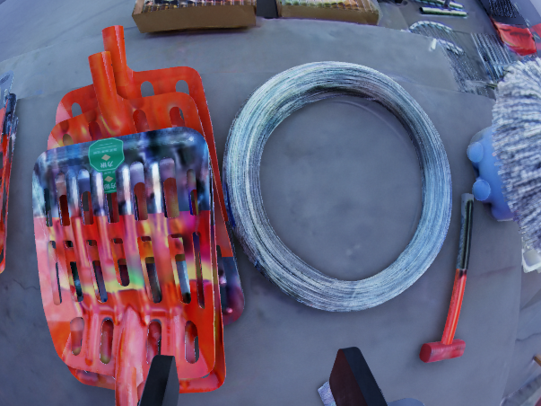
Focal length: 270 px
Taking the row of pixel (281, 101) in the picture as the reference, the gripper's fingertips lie below it.
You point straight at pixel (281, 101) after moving 72 millimetres to the right and 138 millimetres up.
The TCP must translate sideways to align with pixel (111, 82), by 198 millimetres to the left.
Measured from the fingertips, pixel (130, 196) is 361 millimetres away.
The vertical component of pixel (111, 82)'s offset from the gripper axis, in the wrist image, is 171 millimetres up.
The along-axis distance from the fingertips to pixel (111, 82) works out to 332 millimetres.
